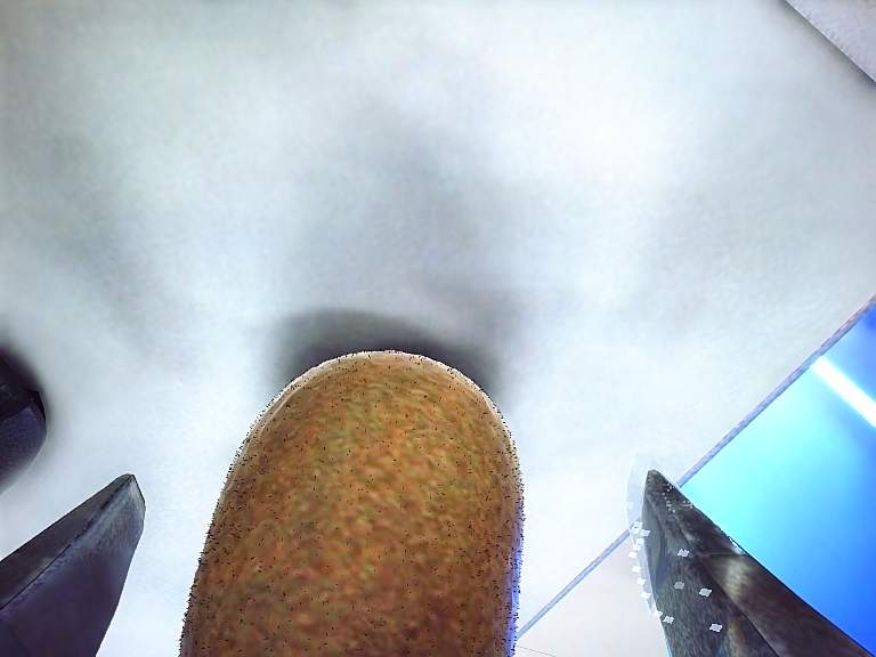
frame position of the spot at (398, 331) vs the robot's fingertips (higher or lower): Higher.
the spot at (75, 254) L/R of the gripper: Left.
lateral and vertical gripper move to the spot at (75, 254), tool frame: Left: 0.05 m and up: 0.04 m.
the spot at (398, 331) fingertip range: 0.03 m.
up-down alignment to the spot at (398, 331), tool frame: Up: 0.02 m.
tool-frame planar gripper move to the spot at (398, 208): Right: 0.00 m and up: 0.05 m.
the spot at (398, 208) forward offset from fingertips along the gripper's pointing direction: 0.02 m.
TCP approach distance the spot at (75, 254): 0.02 m.
